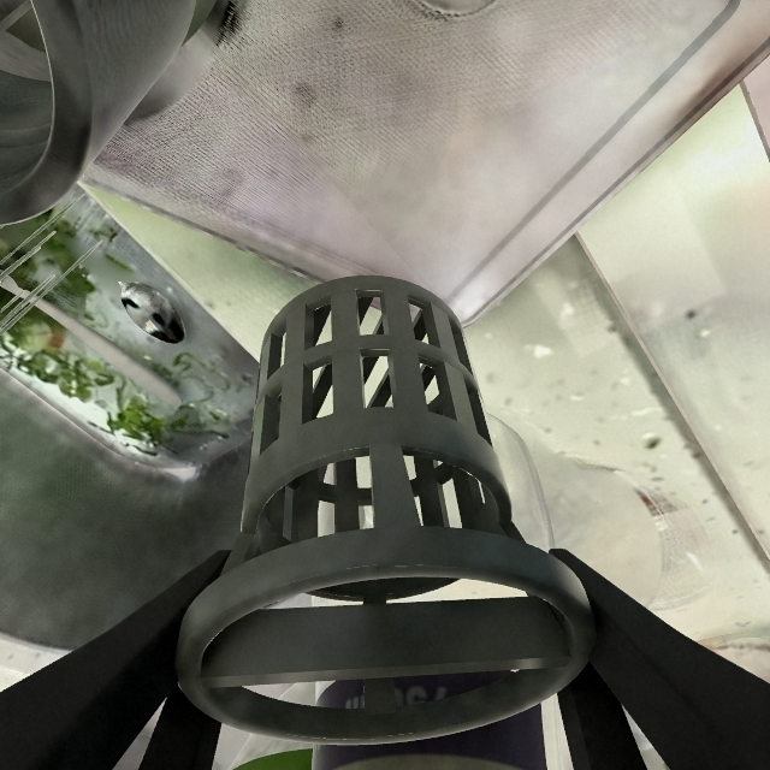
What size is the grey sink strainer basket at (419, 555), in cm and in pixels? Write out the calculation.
Real span: about 7.3 cm
Opposite edges: (356, 744), (469, 350)
Span in the image = sqrt((469 - 356)^2 + (744 - 350)^2) = 410 px
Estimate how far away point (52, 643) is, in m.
0.38
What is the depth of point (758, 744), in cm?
5.4
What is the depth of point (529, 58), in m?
0.12
